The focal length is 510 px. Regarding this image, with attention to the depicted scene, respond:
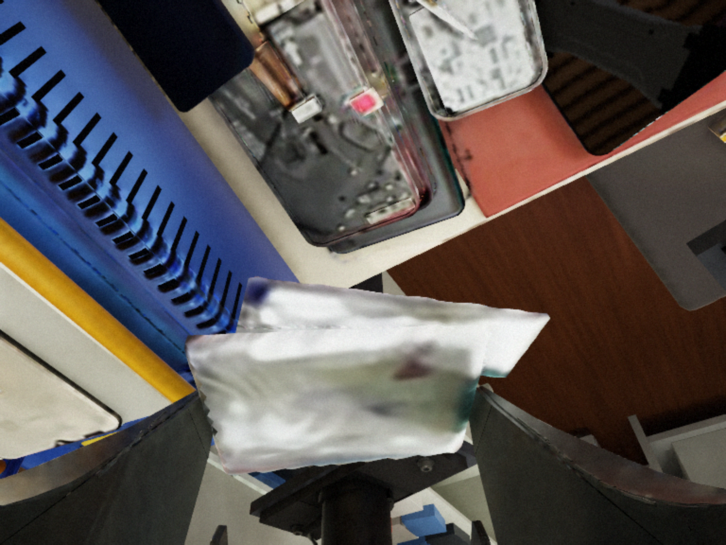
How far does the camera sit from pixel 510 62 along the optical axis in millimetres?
210

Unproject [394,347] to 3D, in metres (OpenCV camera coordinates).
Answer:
(0.008, 0.018, 0.123)

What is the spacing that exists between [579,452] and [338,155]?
17.3 cm

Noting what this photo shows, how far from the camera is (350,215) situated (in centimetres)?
25.7

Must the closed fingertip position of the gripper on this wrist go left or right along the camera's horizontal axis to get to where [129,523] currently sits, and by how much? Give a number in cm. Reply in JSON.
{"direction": "left", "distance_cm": 3.8}

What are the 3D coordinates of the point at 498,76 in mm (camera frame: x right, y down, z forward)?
(57, -82, 214)

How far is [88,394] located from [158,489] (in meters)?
0.121

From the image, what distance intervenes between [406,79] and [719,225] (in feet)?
0.691

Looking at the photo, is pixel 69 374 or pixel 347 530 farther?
pixel 347 530

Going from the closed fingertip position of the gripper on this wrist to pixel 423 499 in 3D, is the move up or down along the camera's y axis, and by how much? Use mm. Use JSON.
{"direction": "down", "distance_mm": 484}

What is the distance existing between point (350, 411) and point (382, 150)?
13.1 centimetres

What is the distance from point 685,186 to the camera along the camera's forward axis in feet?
2.433

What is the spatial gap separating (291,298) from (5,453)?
0.203m

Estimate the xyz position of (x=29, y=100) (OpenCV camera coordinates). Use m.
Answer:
(-0.101, -0.052, 0.156)

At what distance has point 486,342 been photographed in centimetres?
12.6

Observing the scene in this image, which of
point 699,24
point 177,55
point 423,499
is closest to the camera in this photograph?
point 177,55

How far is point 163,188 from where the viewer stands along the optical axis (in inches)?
8.13

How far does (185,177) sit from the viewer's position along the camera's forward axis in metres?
0.226

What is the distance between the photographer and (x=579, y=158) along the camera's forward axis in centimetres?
26.6

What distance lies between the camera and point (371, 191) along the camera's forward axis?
0.247 m

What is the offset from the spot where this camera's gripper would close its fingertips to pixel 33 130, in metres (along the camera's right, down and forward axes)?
(-0.094, -0.074, 0.013)

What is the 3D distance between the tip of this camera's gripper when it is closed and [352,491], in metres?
0.347

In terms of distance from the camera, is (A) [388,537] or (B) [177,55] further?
(A) [388,537]

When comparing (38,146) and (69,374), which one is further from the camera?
(69,374)

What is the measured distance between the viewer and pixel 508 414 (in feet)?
0.385

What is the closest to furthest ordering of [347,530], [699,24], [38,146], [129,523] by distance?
1. [129,523]
2. [38,146]
3. [699,24]
4. [347,530]

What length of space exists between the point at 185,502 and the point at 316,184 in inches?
6.13
